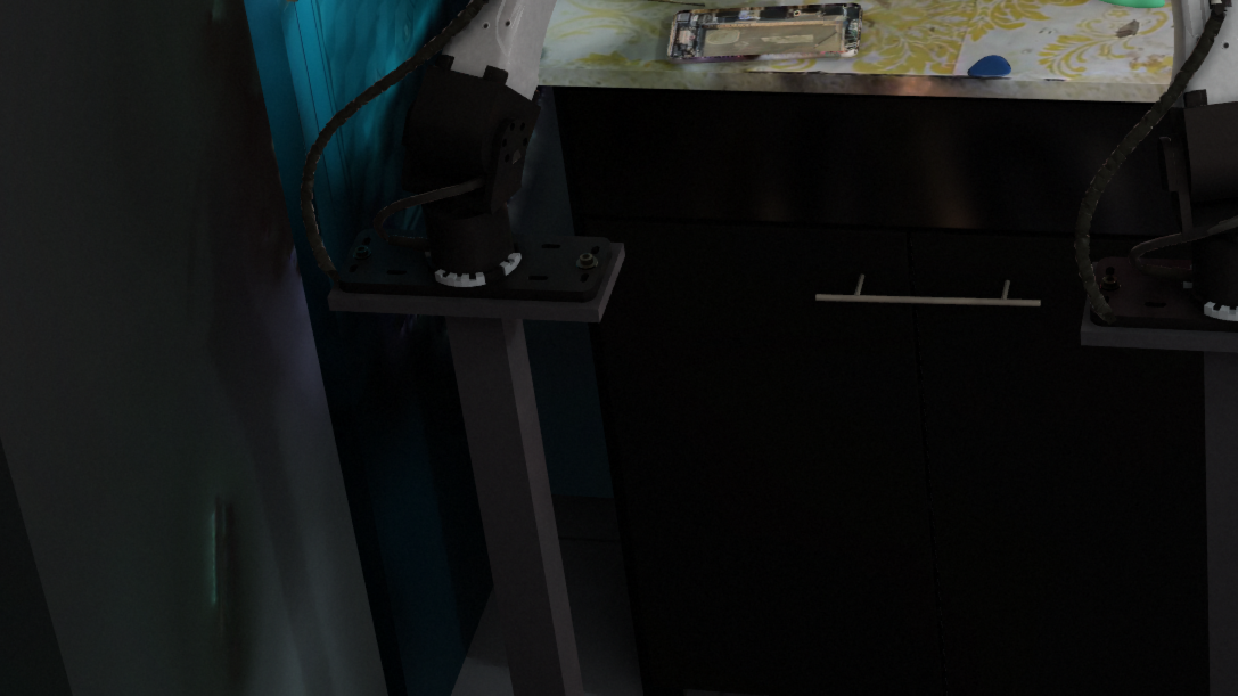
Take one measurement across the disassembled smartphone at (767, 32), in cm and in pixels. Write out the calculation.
True size ~ 15.7 cm
Endpoints: (669, 37), (860, 29)
Size in the image = sqrt((860 - 669)**2 + (37 - 29)**2) = 191 px
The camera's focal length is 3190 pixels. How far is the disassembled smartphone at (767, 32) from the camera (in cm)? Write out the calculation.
Depth = focal length * true size / size in the image = 3190 * 15.7 / 191 = 262.2 cm
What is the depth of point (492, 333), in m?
2.392
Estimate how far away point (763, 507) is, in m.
2.832
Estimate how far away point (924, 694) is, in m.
2.908
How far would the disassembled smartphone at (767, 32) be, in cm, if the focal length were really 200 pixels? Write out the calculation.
Depth = focal length * true size / size in the image = 200 * 15.7 / 191 = 16.4 cm
